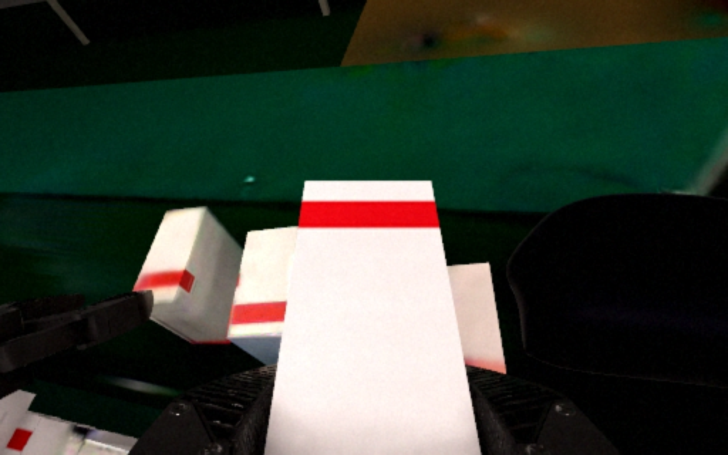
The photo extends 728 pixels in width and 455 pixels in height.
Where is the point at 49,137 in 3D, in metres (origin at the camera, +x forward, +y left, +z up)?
(0.980, 0.775, 0.222)

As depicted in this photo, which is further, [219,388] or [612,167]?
[612,167]

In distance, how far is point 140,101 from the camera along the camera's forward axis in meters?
0.98

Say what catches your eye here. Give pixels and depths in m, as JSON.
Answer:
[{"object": "white cardboard box", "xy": [356, 360], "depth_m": 0.132}]

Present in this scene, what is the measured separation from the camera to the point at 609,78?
0.66 m

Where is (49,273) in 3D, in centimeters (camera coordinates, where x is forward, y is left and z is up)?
(71.1, 56.2, -8.2)

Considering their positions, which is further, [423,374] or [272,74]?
[272,74]

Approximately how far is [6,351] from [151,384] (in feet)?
1.03

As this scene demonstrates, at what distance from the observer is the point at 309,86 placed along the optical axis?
33.45 inches

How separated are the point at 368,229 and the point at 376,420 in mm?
78

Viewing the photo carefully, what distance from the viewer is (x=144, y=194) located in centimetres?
76.6

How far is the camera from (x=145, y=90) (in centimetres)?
100.6

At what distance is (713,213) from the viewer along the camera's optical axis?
38.5cm

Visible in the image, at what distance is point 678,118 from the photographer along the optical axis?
583 mm

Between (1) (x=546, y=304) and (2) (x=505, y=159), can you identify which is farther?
(2) (x=505, y=159)

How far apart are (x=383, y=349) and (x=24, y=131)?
128.5 cm

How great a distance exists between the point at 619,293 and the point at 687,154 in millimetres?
321

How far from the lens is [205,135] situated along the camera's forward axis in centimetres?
83.1
